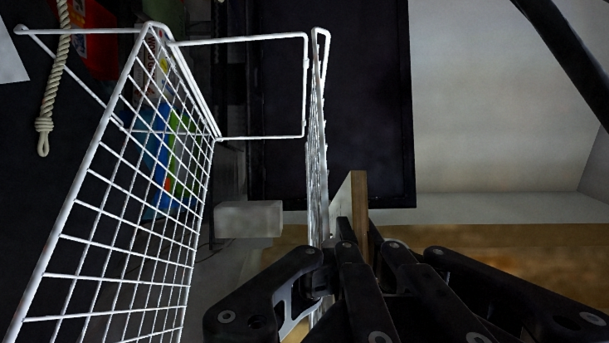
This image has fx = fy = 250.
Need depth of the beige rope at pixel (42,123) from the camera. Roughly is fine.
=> Around 34 centimetres.
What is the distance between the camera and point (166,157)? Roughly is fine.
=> It's about 74 centimetres away.
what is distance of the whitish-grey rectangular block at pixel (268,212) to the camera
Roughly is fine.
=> 76 centimetres, roughly.
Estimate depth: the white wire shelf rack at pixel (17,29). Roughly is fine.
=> Around 31 centimetres.
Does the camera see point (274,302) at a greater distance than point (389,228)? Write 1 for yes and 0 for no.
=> 0
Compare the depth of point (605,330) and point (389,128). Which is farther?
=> That would be point (389,128).
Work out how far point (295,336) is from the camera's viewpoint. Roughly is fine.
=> 46 centimetres from the camera.
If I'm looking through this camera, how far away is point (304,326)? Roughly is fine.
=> Estimated at 45 centimetres.
